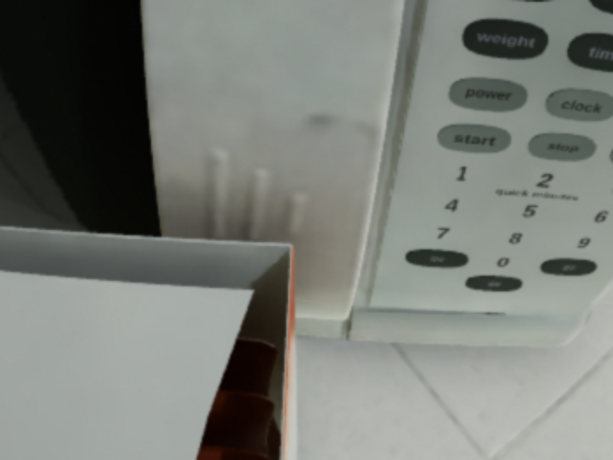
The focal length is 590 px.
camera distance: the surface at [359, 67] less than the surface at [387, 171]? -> yep
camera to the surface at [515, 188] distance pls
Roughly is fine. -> It's 12 centimetres away.
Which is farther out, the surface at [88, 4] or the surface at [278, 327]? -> The surface at [278, 327], I'd say.
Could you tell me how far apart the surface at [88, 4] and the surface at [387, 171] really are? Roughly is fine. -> Looks like 7 centimetres.
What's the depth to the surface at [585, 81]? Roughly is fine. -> Close to 10 centimetres.
